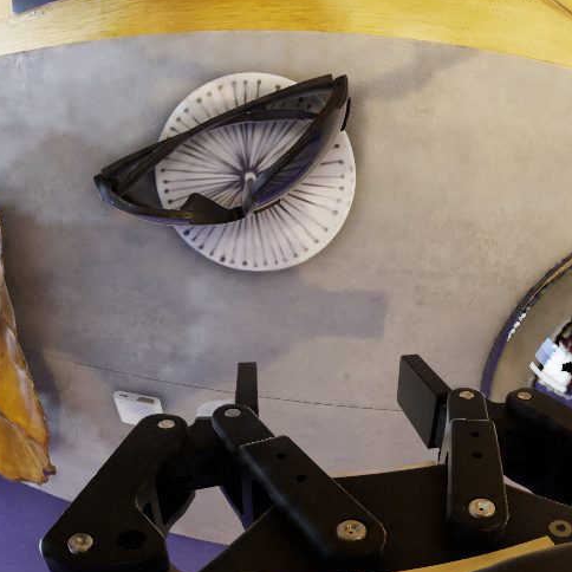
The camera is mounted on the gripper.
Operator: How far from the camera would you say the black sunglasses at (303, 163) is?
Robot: Roughly 6.8 in
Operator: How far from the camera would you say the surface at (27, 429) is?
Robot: Roughly 10.9 in
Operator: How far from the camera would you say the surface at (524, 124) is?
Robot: Roughly 7.2 in
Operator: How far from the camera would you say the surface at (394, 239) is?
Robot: Roughly 8.7 in
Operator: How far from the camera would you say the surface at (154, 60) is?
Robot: Roughly 7.6 in
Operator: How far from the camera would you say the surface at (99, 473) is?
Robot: Roughly 3.4 in
